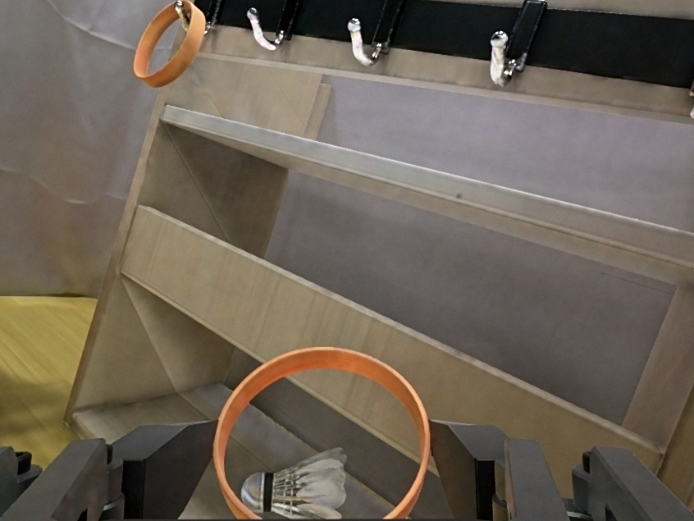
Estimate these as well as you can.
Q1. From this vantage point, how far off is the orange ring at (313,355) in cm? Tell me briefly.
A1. 16.9 cm.

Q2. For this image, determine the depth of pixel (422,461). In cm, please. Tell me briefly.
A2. I'd say 13.6 cm.

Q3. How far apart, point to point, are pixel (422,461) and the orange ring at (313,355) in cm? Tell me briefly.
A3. Best guess: 5.5 cm.

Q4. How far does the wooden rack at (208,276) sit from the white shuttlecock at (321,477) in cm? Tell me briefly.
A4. Estimated: 17.3 cm.

